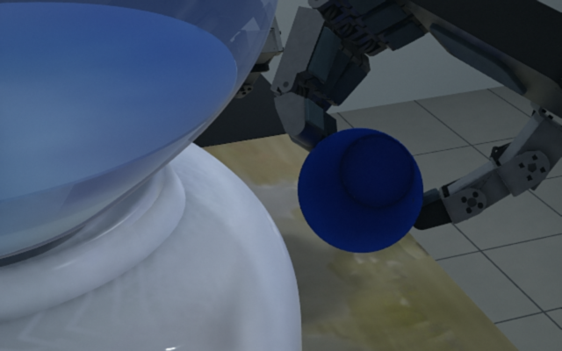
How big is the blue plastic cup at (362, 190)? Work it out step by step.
Actual size ≈ 8.5 cm
Edge pixels: (297, 190), (423, 190)
Apparent size = 423 - 297 = 126 px
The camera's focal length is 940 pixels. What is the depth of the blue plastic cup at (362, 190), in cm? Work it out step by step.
Depth = focal length · actual size / apparent size = 940 · 8.5 / 126 = 63.4 cm
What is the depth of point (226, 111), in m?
1.444
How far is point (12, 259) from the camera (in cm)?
35.0
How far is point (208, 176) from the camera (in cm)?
42.0
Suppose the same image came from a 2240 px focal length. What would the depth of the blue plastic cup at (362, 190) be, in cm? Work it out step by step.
Depth = focal length · actual size / apparent size = 2240 · 8.5 / 126 = 151.1 cm
